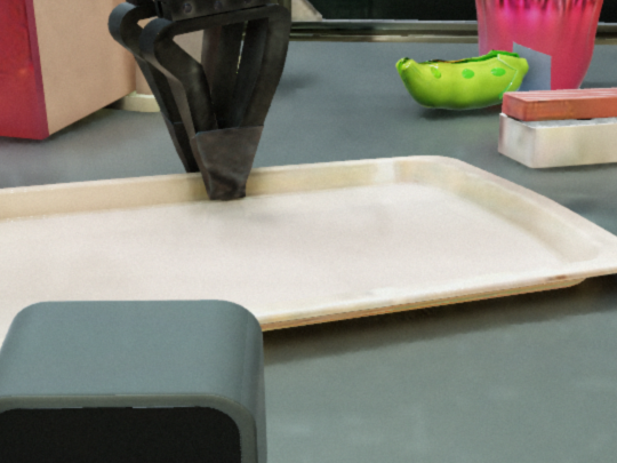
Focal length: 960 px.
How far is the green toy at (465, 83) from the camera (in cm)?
58.4
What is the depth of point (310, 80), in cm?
68.8
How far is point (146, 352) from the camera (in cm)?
15.9
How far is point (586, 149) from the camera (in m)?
0.461
